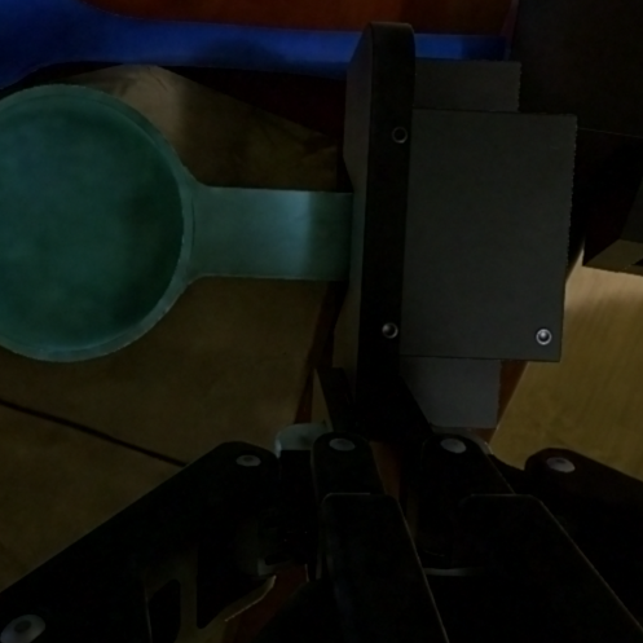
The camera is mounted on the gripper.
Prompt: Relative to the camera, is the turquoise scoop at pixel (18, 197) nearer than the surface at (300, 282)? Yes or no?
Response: Yes

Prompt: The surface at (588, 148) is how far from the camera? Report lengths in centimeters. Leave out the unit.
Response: 19.6

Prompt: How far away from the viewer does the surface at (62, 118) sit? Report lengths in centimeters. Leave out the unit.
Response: 17.3

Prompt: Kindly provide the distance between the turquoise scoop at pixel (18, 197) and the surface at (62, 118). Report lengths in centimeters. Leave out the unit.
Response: 2.9

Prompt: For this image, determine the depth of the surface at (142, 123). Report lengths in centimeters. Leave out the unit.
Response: 15.7

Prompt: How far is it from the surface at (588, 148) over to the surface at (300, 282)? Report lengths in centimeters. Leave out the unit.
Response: 9.5

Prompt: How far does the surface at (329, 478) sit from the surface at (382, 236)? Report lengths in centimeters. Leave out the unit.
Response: 5.6

